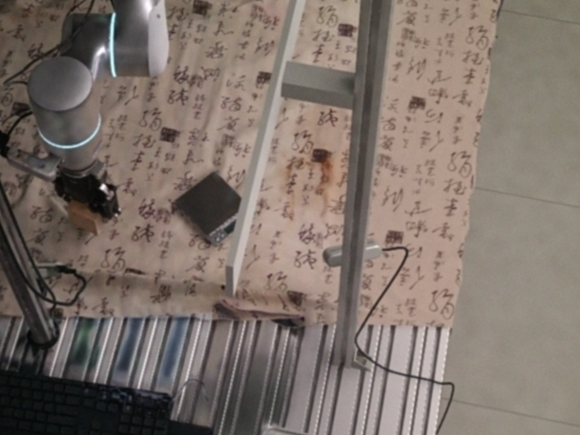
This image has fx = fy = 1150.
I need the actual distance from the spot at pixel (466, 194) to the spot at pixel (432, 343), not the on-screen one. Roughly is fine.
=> approx 32 cm
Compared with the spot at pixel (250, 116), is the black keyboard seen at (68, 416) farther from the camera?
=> no
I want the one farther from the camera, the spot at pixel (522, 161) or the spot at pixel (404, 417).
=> My answer is the spot at pixel (522, 161).
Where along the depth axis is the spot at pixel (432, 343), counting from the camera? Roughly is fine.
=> 209 cm from the camera.
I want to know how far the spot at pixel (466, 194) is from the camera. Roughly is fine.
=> Looks like 223 cm.
